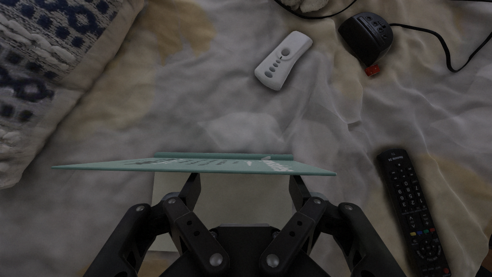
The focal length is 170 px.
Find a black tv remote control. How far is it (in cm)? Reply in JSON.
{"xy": [424, 235], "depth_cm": 28.1}
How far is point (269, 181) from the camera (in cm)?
28.6
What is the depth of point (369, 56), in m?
0.328
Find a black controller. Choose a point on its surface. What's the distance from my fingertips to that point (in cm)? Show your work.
Where the fingertips would meet: pixel (245, 173), depth ≈ 17.8 cm
Black controller: pixel (372, 39), depth ≈ 31.2 cm
Ahead = object depth - fingertip depth = 31.2 - 17.8 = 13.4 cm
Right of the fingertips ≈ 22.9 cm
Down from the fingertips ≈ -21.5 cm
Total distance = sqrt(ahead^2 + right^2 + down^2) = sqrt(13.4^2 + 22.9^2 + (-21.5)^2) = 34.1 cm
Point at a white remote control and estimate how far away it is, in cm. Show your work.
Position in the image: (278, 65)
Edge pixels: (264, 84), (300, 32)
Apparent size = sqrt((300 - 264)^2 + (84 - 32)^2) = 63 px
Physical size ≈ 12.9 cm
Distance from the camera = focal length * physical size / apparent size = 170 * 12.9 / 63 = 34.8 cm
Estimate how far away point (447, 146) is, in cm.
31.7
